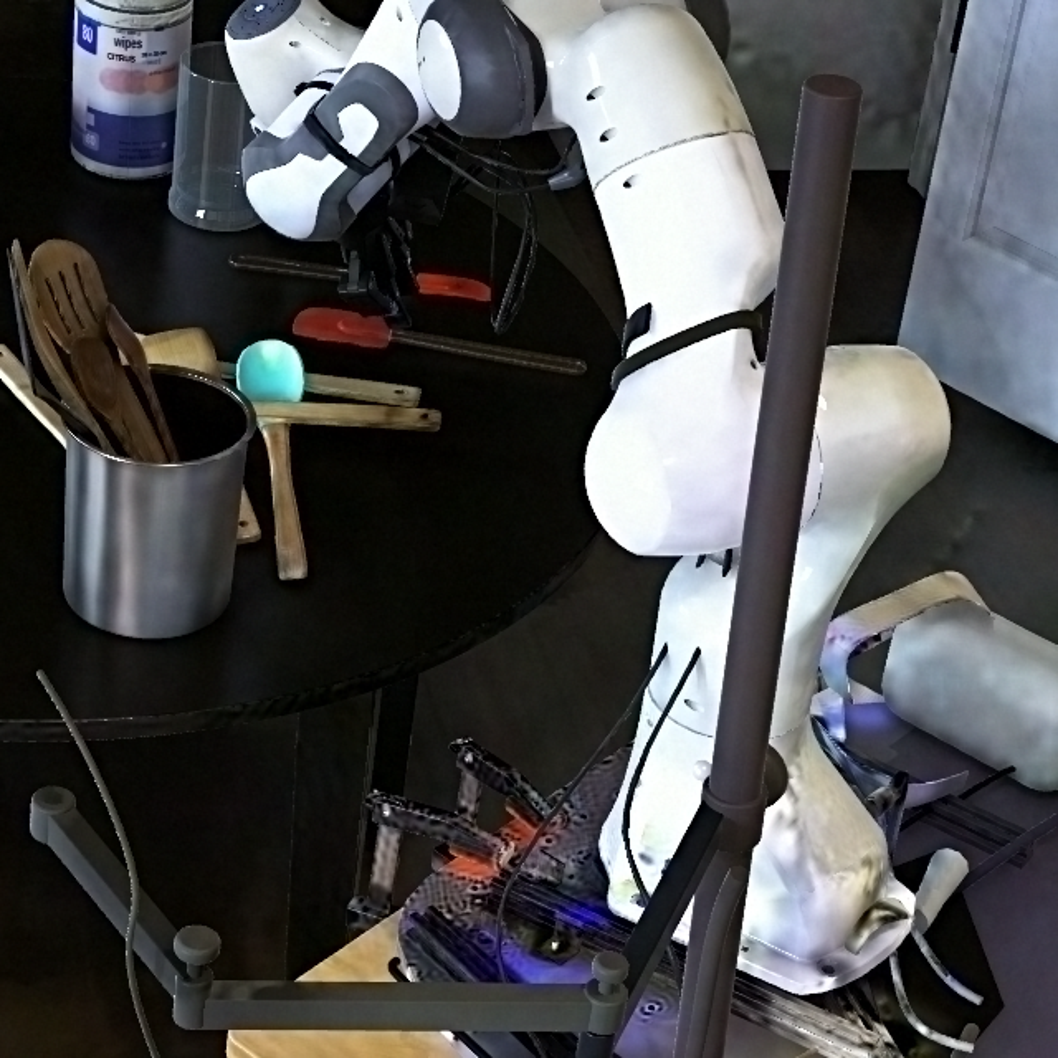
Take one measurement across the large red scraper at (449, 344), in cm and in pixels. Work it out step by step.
Actual size ~ 26.0 cm
Edge pixels: (295, 319), (586, 367)
Size in the image = sqrt((586 - 295)**2 + (367 - 319)**2) = 295 px
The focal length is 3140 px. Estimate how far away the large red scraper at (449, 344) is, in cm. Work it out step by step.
Depth = focal length * actual size / size in the image = 3140 * 26.0 / 295 = 276.7 cm
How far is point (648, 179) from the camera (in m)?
1.982
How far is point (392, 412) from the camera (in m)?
2.608
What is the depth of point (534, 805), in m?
2.234
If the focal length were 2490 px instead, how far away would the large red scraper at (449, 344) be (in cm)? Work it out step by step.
Depth = focal length * actual size / size in the image = 2490 * 26.0 / 295 = 219.5 cm
